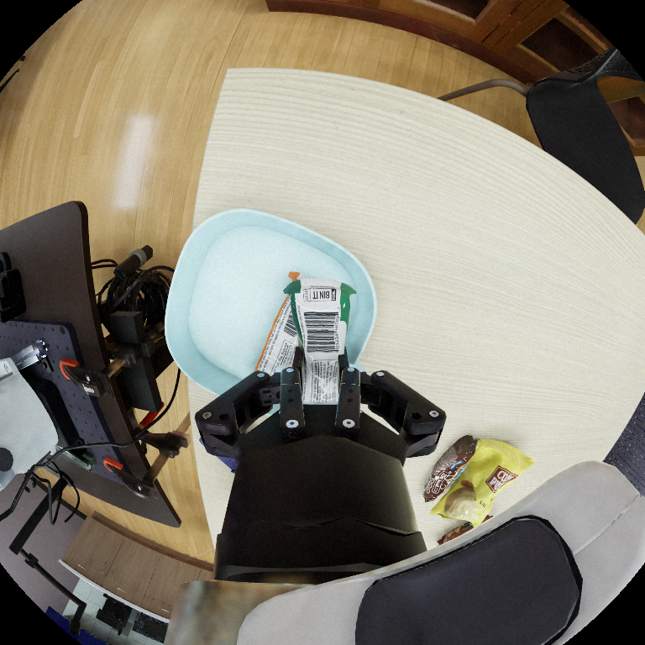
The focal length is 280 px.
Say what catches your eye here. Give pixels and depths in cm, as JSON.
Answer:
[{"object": "yellow snack bag", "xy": [489, 469], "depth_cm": 28.9}, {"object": "brown snack packet", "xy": [458, 454], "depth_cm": 29.8}]

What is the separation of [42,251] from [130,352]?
19.2 centimetres

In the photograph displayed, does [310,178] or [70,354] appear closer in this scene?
[310,178]

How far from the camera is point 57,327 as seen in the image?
0.790 ft

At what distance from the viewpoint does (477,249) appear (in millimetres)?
238

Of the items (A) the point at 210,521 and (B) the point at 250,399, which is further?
(A) the point at 210,521

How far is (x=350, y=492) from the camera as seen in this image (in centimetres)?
6.8

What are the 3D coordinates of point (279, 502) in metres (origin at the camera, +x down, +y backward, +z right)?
(0.051, -0.066, -0.012)

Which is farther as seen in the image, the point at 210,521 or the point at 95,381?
the point at 210,521

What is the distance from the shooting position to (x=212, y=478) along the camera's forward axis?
357 millimetres

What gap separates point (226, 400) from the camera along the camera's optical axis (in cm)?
14.4

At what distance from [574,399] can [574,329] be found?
138mm

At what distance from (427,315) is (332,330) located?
117 millimetres

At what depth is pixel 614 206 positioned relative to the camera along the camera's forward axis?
200 mm

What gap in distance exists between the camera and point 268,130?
0.207 meters

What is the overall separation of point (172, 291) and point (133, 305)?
0.616ft

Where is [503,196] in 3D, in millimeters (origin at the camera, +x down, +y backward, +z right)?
(-126, -218, 182)

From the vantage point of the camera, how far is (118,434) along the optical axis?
0.312 m
